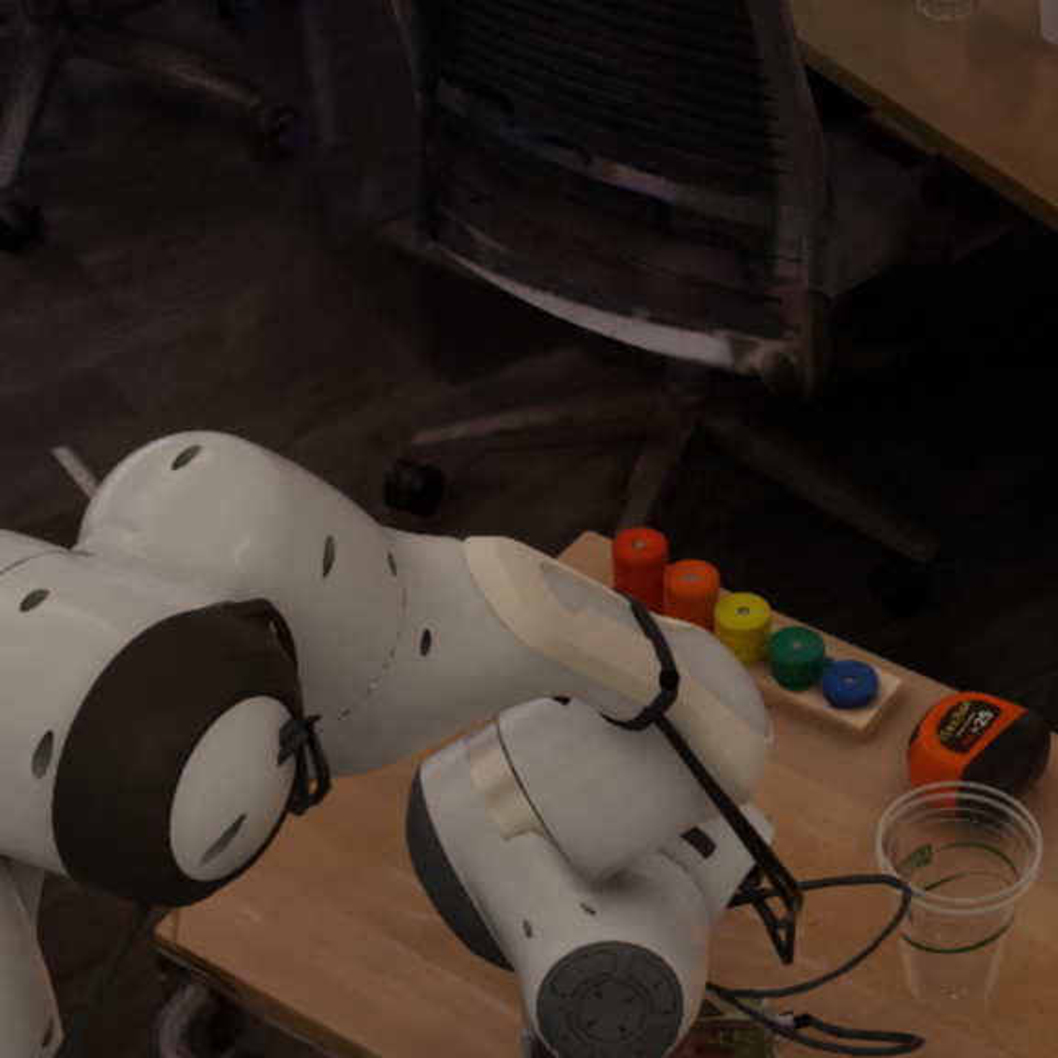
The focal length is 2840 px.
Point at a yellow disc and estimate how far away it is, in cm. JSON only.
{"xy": [754, 621], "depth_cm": 186.7}
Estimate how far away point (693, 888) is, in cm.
143.8
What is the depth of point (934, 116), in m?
2.74
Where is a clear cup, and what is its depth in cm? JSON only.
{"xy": [998, 842], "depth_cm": 165.0}
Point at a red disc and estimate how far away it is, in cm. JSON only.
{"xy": [654, 540], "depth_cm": 189.8}
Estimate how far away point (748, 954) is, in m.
1.70
